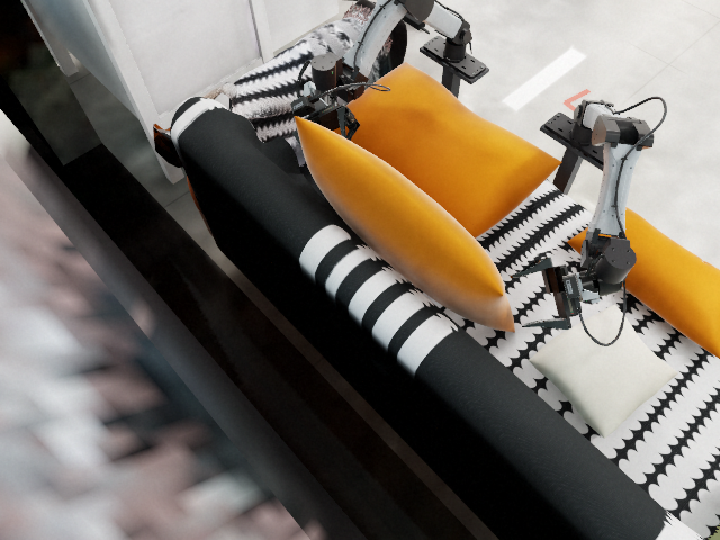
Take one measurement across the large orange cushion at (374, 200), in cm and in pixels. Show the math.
Real size ≈ 56.6 cm
Endpoints: (298, 134), (513, 319)
Size in pixels = √((513 − 298)² + (319 − 134)²) = 284 px
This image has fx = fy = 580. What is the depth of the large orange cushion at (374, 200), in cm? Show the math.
Distance from the camera = focal length × real size ÷ size in pixels = 580 × 56.6 ÷ 284 = 115.6 cm
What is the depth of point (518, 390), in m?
0.965
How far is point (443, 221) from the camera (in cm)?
102.6
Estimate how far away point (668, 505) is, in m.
1.124
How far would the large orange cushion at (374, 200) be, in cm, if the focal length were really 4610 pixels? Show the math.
Distance from the camera = focal length × real size ÷ size in pixels = 4610 × 56.6 ÷ 284 = 918.8 cm
